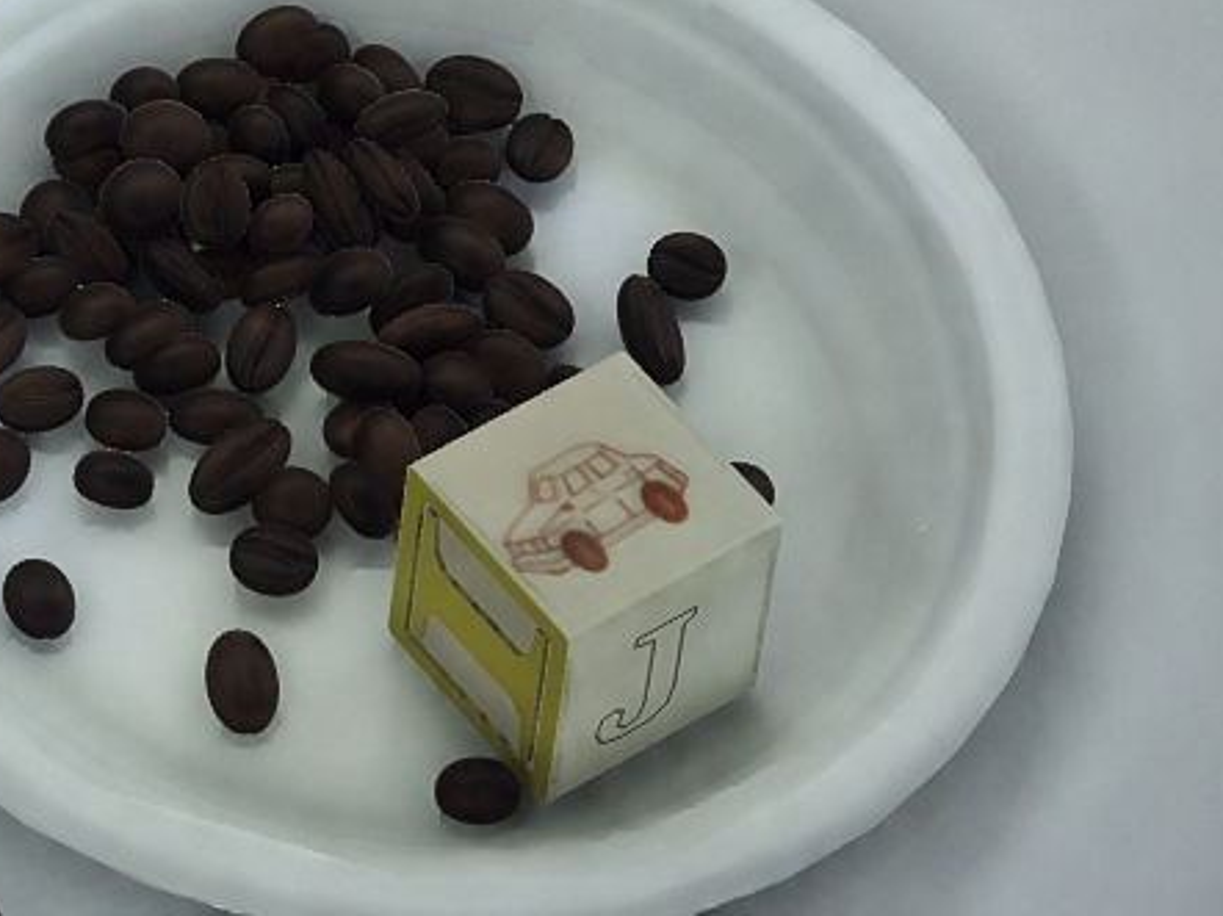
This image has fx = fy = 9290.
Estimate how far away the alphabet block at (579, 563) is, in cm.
108.4
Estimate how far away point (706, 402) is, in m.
1.069
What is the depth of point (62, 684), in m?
1.035
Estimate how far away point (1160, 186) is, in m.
1.098
